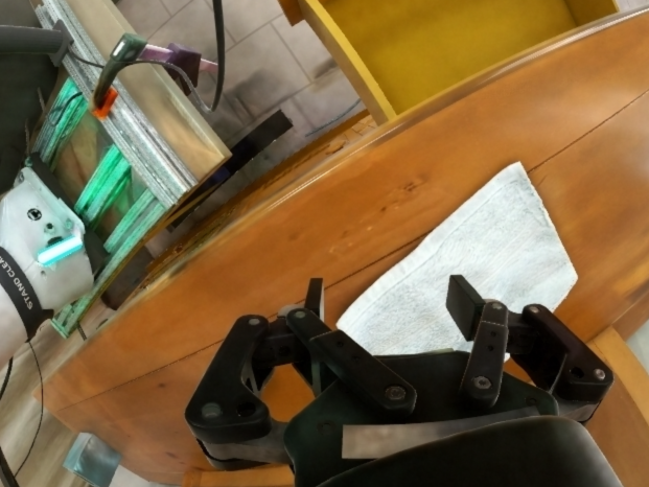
Work out how far the blue tissue box located at (94, 464) is from the camera's viewpoint. (in inches)
17.0

Which one is closer to the lens, pixel (153, 485) or pixel (393, 348), in this image?
pixel (393, 348)

Say whether pixel (401, 66) is located less than 30 inches from the camera that shot this. (yes/no)
yes

Depth reading at pixel (90, 414), in inches?
16.7

Measure the straight-line distance from the blue tissue box located at (94, 464) to pixel (512, 18). (in inches)
52.3

How much is the distance from pixel (90, 414) to pixel (401, 66), in inches?
35.9

Which has the lower depth value, pixel (235, 107) or pixel (512, 18)?
pixel (512, 18)

Pixel (484, 314) is how far from the camera, in inches?
4.3

